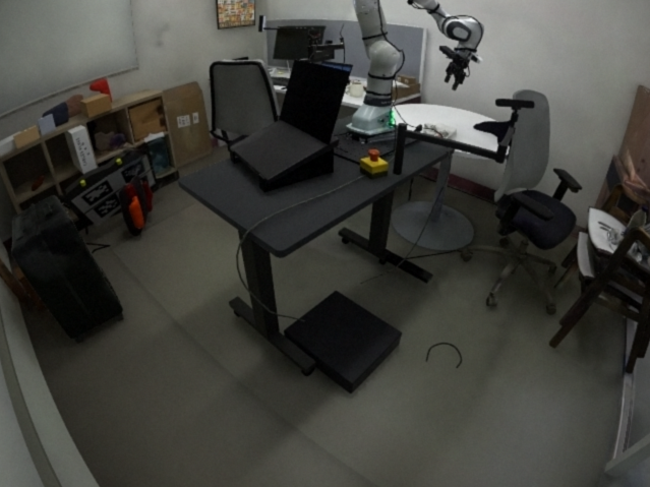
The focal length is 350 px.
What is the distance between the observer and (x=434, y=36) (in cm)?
228.5

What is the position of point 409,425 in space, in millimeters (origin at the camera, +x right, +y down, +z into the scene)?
(342, 740, 1254)

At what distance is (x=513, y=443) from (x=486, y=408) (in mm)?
207

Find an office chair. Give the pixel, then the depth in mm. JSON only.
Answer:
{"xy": [542, 222], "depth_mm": 1588}

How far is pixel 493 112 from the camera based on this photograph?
2.312 metres

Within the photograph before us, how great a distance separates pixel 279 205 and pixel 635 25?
250.2 centimetres

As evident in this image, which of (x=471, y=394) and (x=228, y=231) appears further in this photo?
(x=228, y=231)

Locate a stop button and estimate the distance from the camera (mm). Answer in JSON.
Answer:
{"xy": [378, 170], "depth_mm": 1170}

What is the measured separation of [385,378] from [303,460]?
0.508 meters

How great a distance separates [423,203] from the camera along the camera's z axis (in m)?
2.578

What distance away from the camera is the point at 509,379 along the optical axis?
4.557ft

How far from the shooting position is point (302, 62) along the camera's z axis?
117.8 centimetres

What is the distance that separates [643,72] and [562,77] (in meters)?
0.621

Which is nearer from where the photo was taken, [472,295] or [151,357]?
[151,357]

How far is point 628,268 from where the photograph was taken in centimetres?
112.3

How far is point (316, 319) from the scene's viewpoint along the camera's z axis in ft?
5.218

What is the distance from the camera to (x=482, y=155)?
1.025m

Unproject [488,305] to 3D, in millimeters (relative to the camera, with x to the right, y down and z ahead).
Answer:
(888, 337, 1727)

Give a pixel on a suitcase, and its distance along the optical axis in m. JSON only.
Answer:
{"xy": [51, 246], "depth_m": 1.246}

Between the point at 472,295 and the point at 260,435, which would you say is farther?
the point at 472,295
